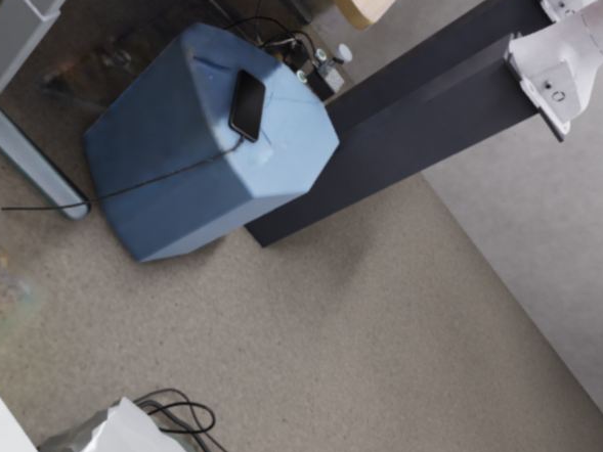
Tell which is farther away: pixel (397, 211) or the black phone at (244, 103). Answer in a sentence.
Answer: Pixel (397, 211) sits farther back.
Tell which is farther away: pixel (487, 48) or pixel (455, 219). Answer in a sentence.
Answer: Pixel (455, 219) sits farther back.
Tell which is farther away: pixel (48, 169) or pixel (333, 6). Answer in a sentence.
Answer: Pixel (333, 6) sits farther back.
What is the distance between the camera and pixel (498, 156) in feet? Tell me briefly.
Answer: About 8.1 feet from the camera.
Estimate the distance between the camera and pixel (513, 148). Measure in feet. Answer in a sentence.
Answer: It's about 8.0 feet away.
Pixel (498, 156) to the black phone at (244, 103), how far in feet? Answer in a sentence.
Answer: It comes to 5.0 feet.
